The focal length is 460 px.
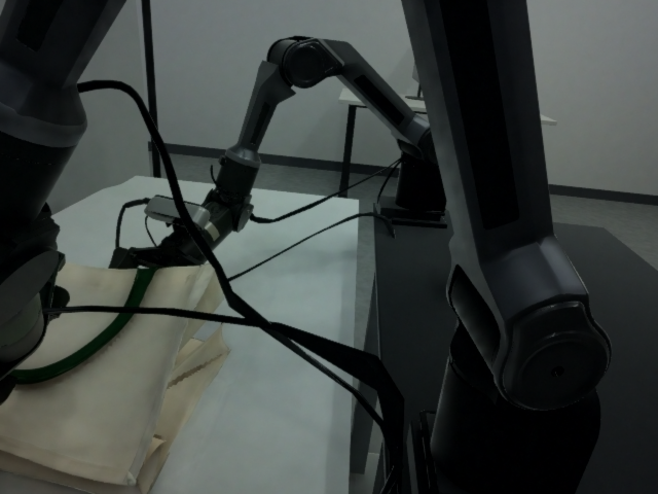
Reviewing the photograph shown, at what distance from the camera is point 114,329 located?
49.7 centimetres

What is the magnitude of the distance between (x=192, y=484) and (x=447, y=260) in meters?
0.486

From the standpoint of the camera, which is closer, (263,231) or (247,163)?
(247,163)

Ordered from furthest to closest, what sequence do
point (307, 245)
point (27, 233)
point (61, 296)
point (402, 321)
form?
point (307, 245) → point (402, 321) → point (61, 296) → point (27, 233)

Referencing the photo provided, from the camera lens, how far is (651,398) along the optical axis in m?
0.481

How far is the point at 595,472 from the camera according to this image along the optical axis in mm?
388

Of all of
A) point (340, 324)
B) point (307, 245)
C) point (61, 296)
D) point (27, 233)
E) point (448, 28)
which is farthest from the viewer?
point (307, 245)

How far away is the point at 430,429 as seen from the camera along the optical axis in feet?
1.171

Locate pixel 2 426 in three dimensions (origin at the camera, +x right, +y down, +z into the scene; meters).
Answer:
(-0.289, 0.159, 0.412)

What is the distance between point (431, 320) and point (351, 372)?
0.295 metres

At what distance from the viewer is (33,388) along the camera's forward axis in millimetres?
451

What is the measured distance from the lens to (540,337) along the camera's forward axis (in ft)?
0.765

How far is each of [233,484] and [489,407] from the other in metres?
0.276

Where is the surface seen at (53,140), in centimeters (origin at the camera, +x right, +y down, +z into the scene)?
(-11.9, -4.6, 20.1)

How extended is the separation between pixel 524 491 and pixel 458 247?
0.171 m

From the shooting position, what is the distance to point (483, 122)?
21.0cm

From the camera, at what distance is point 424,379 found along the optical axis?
0.477 meters

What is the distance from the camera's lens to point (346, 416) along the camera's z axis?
527mm

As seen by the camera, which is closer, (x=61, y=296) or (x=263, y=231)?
(x=61, y=296)

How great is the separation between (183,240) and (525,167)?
501 mm

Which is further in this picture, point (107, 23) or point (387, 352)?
point (387, 352)

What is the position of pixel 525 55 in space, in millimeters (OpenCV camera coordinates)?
(86, -83, 202)

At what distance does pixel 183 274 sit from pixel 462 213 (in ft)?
1.230
